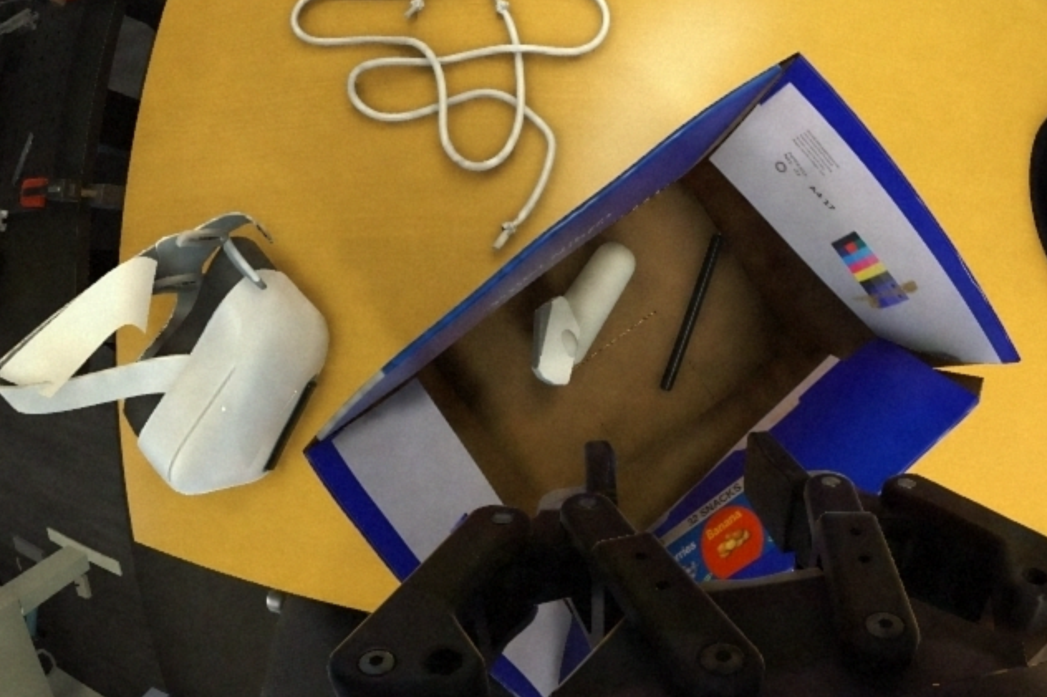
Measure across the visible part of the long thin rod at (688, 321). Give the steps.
Real size ≈ 12.2 cm
Endpoints: (665, 390), (719, 235)
Size in the image = √((719 − 665)² + (390 − 235)²) = 164 px
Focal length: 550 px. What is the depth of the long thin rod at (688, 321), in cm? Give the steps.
Depth = focal length × real size / size in the image = 550 × 12.2 / 164 = 40.9 cm
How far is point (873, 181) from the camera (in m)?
0.185
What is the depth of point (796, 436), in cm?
24.9
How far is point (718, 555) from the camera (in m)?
0.227
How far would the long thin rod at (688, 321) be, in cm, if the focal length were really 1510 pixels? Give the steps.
Depth = focal length × real size / size in the image = 1510 × 12.2 / 164 = 112.3 cm
